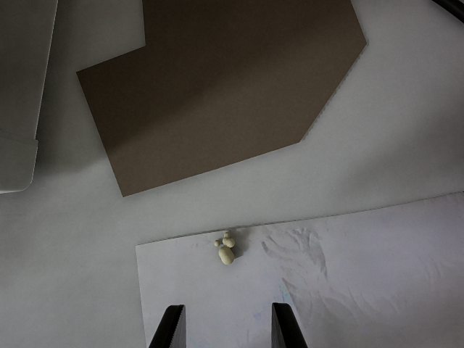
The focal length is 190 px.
Q1. If we only count the gripper's forward direction, how far is point (17,119) from the fingertips?
A1. 5 centimeters.

Q2. What's the distance between the gripper's fingertips and point (371,267)?
A2. 11 centimeters.

Q3. What's the left-right separation from the fingertips to point (169,38)?
A3. 5 centimeters left.

